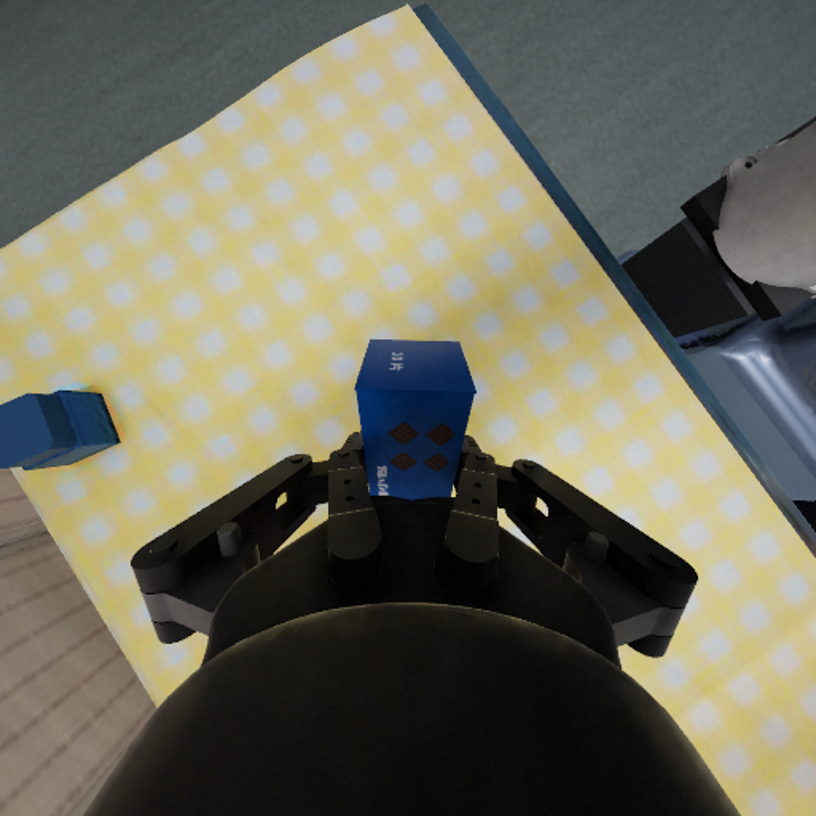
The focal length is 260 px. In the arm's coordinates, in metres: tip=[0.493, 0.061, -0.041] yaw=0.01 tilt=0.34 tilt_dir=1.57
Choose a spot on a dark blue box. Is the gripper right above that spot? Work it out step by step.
Dark blue box: pixel (67, 426)
Spot straight below the gripper: (410, 440)
Error right in the image ~ -0.350 m
Error up in the image ~ 0.001 m
Image right, in the arm's axes = (cos(yaw), sin(yaw)) = (cos(0.01), sin(0.01)) = (1.000, 0.010)
Image up, in the arm's axes = (-sin(yaw), cos(yaw)) = (-0.010, 1.000)
Move = error right * image right + error up * image up = -0.350 * (1.000, 0.010) + 0.001 * (-0.010, 1.000) = (-0.350, -0.002) m
Target = tip + move = (0.493, 0.061) + (-0.350, -0.002) = (0.143, 0.059) m
Distance to move = sqrt((-0.350)**2 + (-0.002)**2) = 0.350 m
Lined up (within 0.02 m)? 0.350 >= 0.02, so no
